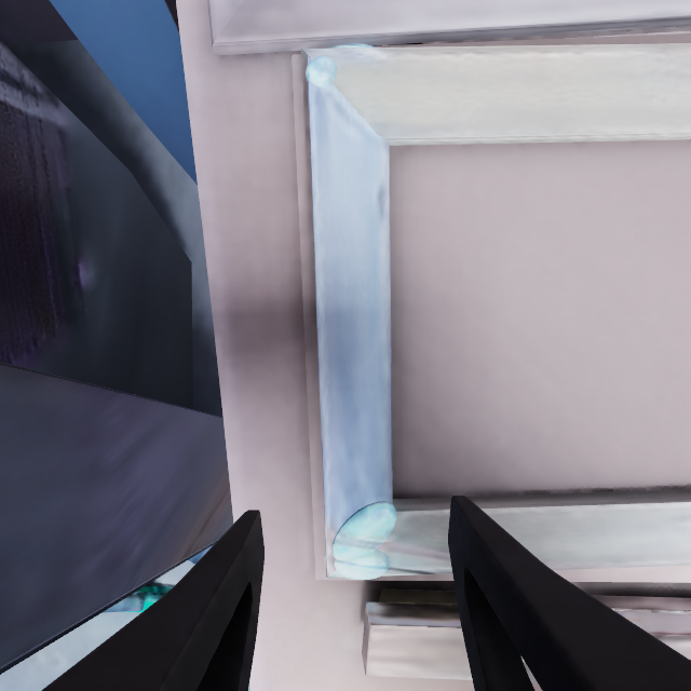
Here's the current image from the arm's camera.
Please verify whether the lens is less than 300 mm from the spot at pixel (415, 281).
Yes
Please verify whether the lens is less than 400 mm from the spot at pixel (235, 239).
Yes
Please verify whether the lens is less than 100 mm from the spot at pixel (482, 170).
No
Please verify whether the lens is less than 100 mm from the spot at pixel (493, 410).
No
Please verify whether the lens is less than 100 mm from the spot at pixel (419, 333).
No
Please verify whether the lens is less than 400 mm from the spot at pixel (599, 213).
Yes
